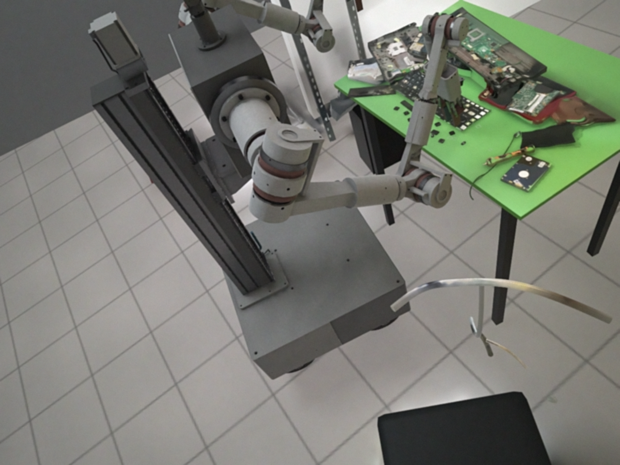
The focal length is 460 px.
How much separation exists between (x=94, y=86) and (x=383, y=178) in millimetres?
670

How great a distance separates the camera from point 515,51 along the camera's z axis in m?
1.370

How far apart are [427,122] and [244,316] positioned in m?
0.915

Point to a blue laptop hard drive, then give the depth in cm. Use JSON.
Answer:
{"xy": [520, 180], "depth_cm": 114.0}

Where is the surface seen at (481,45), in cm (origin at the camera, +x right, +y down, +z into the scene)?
(52.2, -57.0, 140.4)

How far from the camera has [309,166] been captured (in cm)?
85.6

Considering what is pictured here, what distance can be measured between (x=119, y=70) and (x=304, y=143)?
0.456m

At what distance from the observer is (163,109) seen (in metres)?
1.076

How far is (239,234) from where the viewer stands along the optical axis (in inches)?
53.76

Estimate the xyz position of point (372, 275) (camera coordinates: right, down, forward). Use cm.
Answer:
(21.2, 14.5, 155.6)

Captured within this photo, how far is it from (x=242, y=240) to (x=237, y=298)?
32.5cm

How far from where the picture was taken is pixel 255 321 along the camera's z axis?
61.87 inches

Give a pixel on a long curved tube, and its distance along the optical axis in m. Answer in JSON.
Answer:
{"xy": [603, 317], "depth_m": 0.992}

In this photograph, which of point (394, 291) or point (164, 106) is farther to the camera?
point (394, 291)

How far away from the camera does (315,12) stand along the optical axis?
4.817ft

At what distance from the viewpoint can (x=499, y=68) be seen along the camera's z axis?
133.0 cm

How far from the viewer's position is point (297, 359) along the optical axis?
1594mm

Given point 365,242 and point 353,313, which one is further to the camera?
point 365,242

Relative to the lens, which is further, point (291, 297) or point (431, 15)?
point (291, 297)
